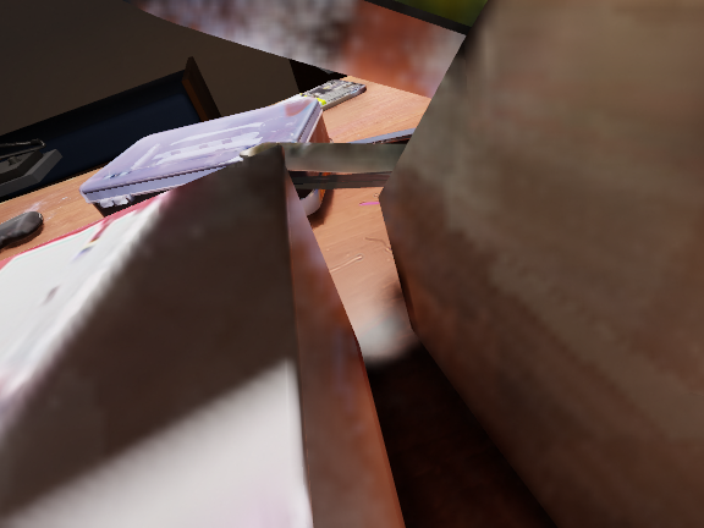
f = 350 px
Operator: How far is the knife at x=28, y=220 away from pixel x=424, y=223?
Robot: Measured in 3D, the distance from the knife at x=28, y=220 to pixel x=424, y=223 is 0.368m.
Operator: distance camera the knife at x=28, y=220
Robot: From the lens, the knife at x=28, y=220 is about 0.296m away.
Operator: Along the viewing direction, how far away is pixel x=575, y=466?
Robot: The camera is separated from pixel x=575, y=466 by 0.065m.
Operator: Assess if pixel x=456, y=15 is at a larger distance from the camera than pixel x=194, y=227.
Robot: yes
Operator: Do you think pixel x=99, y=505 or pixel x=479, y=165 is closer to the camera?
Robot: Of pixel x=99, y=505 and pixel x=479, y=165, the one in front from the camera's view is pixel x=99, y=505.
